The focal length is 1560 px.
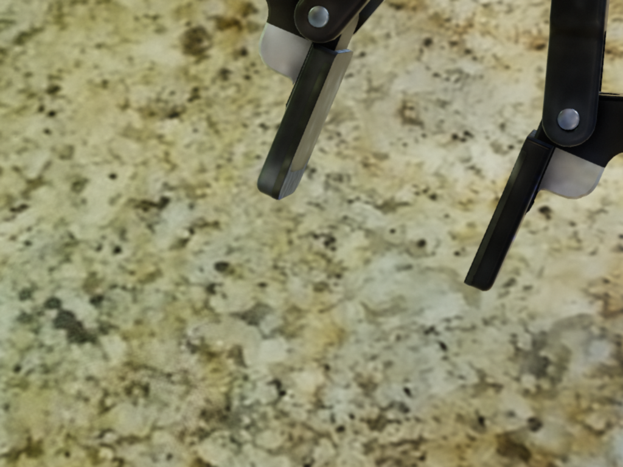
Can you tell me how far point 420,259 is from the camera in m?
0.505

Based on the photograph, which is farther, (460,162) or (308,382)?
(460,162)

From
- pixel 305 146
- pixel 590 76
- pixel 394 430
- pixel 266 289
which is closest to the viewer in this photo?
pixel 590 76

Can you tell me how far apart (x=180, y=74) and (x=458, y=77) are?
99 millimetres

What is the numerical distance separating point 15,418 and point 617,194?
0.683 feet

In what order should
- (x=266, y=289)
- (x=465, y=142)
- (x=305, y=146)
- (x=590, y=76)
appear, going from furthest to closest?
(x=465, y=142), (x=266, y=289), (x=305, y=146), (x=590, y=76)

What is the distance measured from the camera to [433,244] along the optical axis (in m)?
0.508

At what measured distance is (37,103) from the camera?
55.0 centimetres

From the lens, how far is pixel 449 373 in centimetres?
47.9

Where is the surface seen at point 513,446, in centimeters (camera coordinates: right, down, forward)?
(6.0, 6.3, 46.3)

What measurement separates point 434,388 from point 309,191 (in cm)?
8.6

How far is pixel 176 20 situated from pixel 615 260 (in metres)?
0.184

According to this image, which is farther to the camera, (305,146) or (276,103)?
(276,103)

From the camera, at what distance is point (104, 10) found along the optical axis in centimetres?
57.7

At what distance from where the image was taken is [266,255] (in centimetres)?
50.8

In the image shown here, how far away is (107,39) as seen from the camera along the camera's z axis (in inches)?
22.36

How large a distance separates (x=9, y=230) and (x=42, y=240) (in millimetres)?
12

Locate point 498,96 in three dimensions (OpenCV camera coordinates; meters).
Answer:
(0.065, -0.048, 0.546)

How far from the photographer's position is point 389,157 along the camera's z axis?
53.1cm

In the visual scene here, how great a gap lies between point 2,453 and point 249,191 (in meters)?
0.122

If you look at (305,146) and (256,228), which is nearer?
(305,146)

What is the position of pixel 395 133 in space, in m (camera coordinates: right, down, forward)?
(0.029, -0.034, 0.537)

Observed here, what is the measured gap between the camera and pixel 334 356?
0.484 metres
